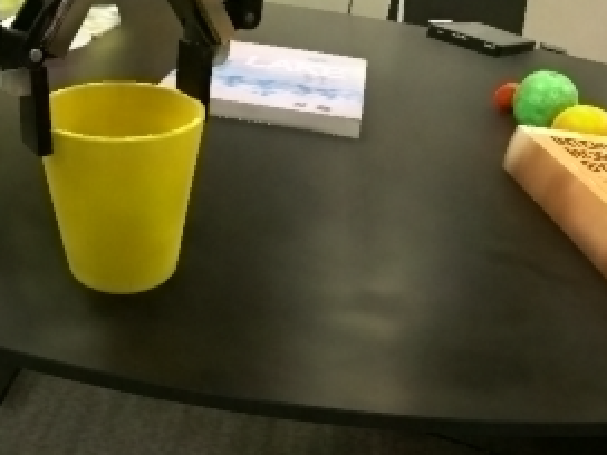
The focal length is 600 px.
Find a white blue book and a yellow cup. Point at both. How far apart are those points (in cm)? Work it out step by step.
White blue book: pixel (315, 99), depth ≈ 60.2 cm
Yellow cup: pixel (152, 139), depth ≈ 23.2 cm
Gap across the image ≈ 8.6 cm
Depth gap = 60.2 - 23.2 = 37.0 cm
Total distance = √(gap across the image² + depth gap²) = √(8.6² + 37.0²) = 38.0 cm
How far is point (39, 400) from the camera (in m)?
1.05
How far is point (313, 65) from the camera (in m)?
0.74
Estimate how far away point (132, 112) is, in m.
0.30
